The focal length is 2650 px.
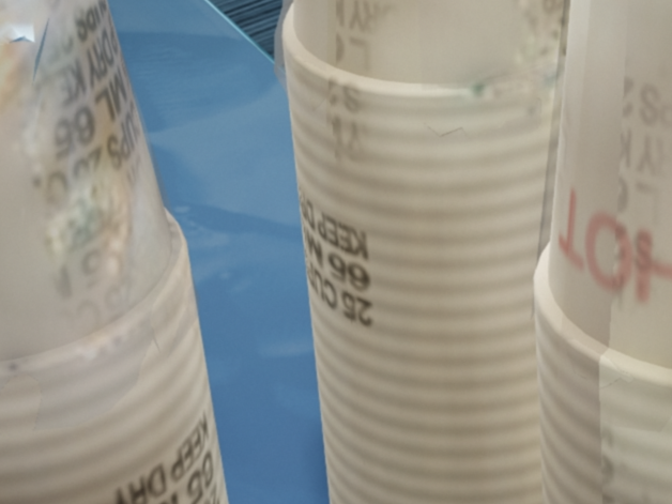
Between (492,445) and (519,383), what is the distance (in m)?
0.013

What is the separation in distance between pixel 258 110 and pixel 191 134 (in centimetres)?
2.0

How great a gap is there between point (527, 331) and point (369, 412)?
0.033 m

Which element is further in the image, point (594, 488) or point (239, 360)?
point (239, 360)

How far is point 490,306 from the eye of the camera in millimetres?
432

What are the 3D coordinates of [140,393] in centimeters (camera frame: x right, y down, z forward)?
(-2.8, 2.0, 37.7)

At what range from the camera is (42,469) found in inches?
14.71

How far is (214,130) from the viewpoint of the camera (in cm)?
67.5

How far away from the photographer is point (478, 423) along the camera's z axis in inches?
17.47

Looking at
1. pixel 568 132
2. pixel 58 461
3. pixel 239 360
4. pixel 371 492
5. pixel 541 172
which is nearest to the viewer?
pixel 568 132

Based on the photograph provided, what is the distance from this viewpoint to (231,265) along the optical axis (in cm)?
61.7

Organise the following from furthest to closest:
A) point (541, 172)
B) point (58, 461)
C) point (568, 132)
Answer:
point (541, 172)
point (58, 461)
point (568, 132)

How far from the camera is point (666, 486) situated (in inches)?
13.53

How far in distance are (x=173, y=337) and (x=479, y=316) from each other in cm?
7.0

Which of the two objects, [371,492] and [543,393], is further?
[371,492]

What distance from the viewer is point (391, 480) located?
45.6cm

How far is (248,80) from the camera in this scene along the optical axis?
0.697 meters

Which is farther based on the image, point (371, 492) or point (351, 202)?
point (371, 492)

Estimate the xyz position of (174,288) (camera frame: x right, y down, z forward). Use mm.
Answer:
(-23, 5, 380)

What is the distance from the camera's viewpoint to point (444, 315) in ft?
1.420

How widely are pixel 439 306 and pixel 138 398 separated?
0.237 feet

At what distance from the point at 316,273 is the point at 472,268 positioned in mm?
32

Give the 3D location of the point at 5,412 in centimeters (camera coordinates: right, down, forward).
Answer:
(-4.6, 2.2, 36.8)
